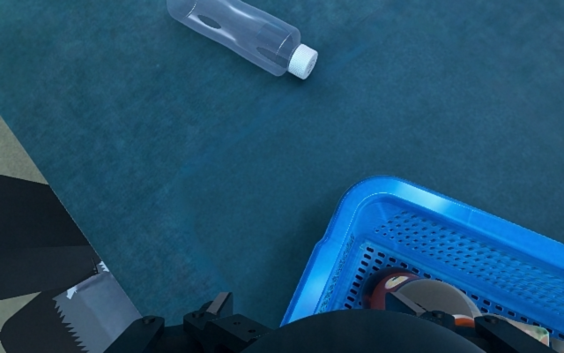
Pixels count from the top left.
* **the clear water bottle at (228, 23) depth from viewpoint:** 12.7 inches
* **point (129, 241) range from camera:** 13.1 inches
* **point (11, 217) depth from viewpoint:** 17.4 inches
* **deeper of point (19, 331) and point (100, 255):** Point (19, 331)
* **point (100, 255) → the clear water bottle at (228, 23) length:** 11.1 inches
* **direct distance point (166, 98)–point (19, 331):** 36.6 inches
